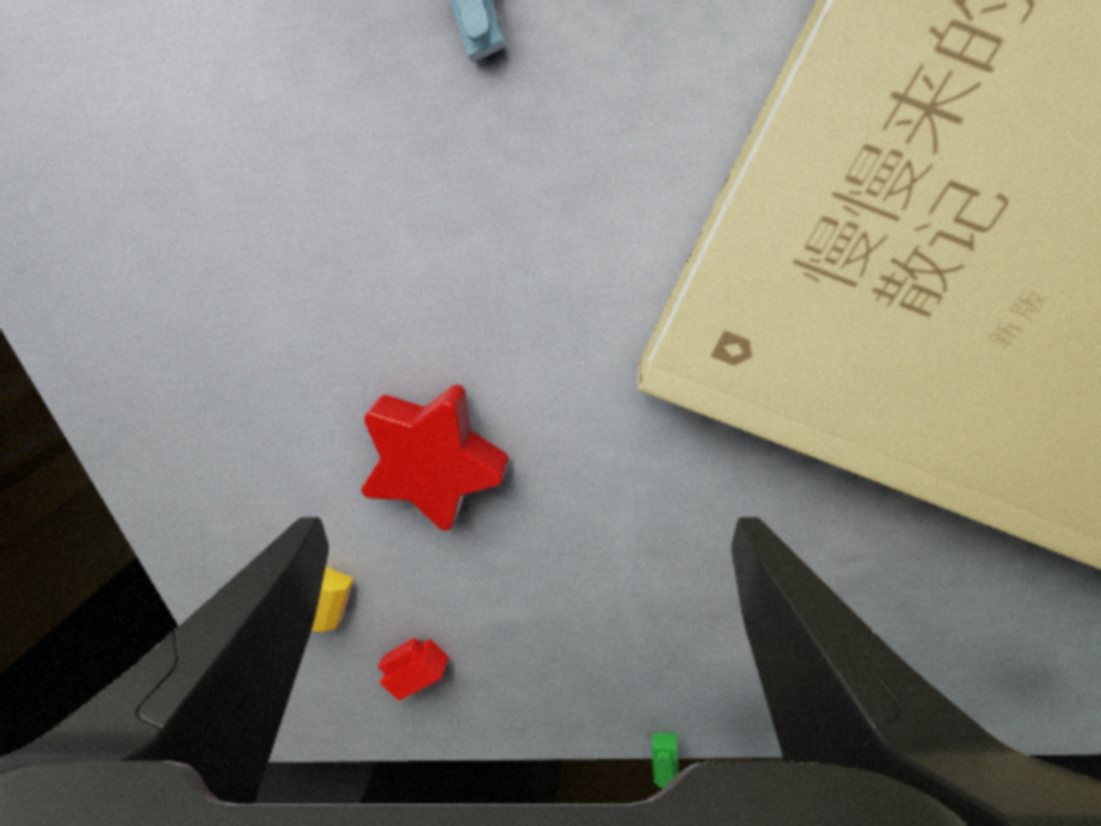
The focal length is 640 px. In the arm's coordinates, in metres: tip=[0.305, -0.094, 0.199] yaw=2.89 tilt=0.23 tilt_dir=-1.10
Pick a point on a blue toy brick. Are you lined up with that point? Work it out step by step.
Blue toy brick: at (473, 18)
Where the gripper would land: (589, 335)
Gap right in the picture ≈ -0.038 m
Gap up in the picture ≈ 0.106 m
Picture right, in the arm's axes = (cos(yaw), sin(yaw)) = (cos(2.89), sin(2.89)) = (-0.969, 0.249)
Picture up, in the arm's axes = (-sin(yaw), cos(yaw)) = (-0.249, -0.969)
Move = gap right × picture right + gap up × picture up = -0.038 × (-0.969, 0.249) + 0.106 × (-0.249, -0.969) = (0.010, -0.112) m
New position = tip + move = (0.305, -0.094) + (0.010, -0.112) = (0.315, -0.206) m
Distance to move = √(0.010² + (-0.112)²) = 0.112 m
Lined up (within 0.02 m)? 0.112 ≥ 0.02, so no
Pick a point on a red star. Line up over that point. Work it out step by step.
Red star: at (422, 470)
Where the gripper would land: (589, 335)
Gap right in the picture ≈ -0.067 m
Gap up in the picture ≈ -0.057 m
Picture right, in the arm's axes = (cos(yaw), sin(yaw)) = (cos(2.89), sin(2.89)) = (-0.969, 0.249)
Picture up, in the arm's axes = (-sin(yaw), cos(yaw)) = (-0.249, -0.969)
Move = gap right × picture right + gap up × picture up = -0.067 × (-0.969, 0.249) + (-0.057) × (-0.249, -0.969) = (0.079, 0.039) m
New position = tip + move = (0.305, -0.094) + (0.079, 0.039) = (0.384, -0.055) m
Distance to move = √(0.079² + 0.039²) = 0.088 m
Lined up already (within 0.02 m)? 0.088 ≥ 0.02, so no
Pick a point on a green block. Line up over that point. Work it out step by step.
Green block: at (663, 768)
Where the gripper would land: (589, 335)
Gap right in the picture ≈ 0.047 m
Gap up in the picture ≈ -0.231 m
Picture right, in the arm's axes = (cos(yaw), sin(yaw)) = (cos(2.89), sin(2.89)) = (-0.969, 0.249)
Picture up, in the arm's axes = (-sin(yaw), cos(yaw)) = (-0.249, -0.969)
Move = gap right × picture right + gap up × picture up = 0.047 × (-0.969, 0.249) + (-0.231) × (-0.249, -0.969) = (0.012, 0.236) m
New position = tip + move = (0.305, -0.094) + (0.012, 0.236) = (0.317, 0.142) m
Distance to move = √(0.012² + 0.236²) = 0.236 m
Lined up already (within 0.02 m)? 0.236 ≥ 0.02, so no
